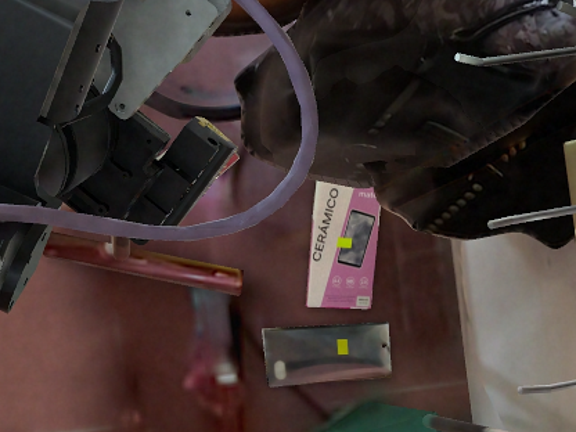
Operator: distance from camera to the spot at <129, 370>?
Robot: The depth is 225 centimetres.
Operator: What's the as-the-crow-flies distance from the silver screen protector pack at <306, 364> to the spot at <85, 252>?
Robot: They're about 34 centimetres apart.
Operator: Between the spot at <535, 104> and the silver screen protector pack at <306, 364>, which is nearer the lens?
Robot: Closer: the spot at <535, 104>
Operator: How far does the spot at <294, 338> sit from the spot at <54, 306>?
Robot: Roughly 33 centimetres in a straight line.
Operator: How far away does the spot at <272, 261> sit from the point where this was shot?
Robot: It's roughly 227 centimetres from the lens.
